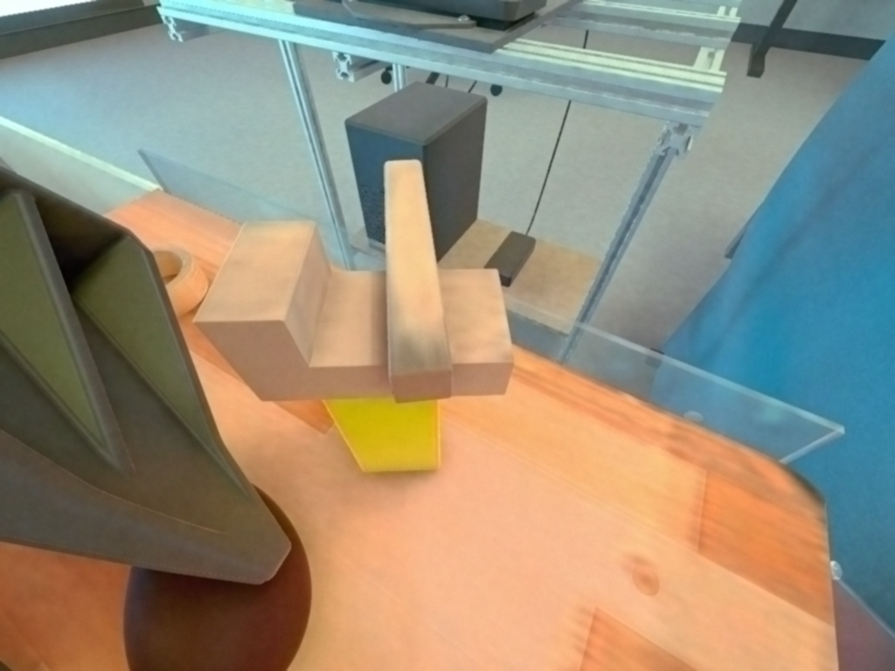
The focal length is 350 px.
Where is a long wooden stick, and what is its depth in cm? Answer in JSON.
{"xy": [406, 203], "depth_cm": 8.6}
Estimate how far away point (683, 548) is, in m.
0.117
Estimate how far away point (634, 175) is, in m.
1.330
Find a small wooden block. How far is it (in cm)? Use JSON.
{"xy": [289, 290], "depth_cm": 6.3}
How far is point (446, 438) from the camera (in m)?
0.139
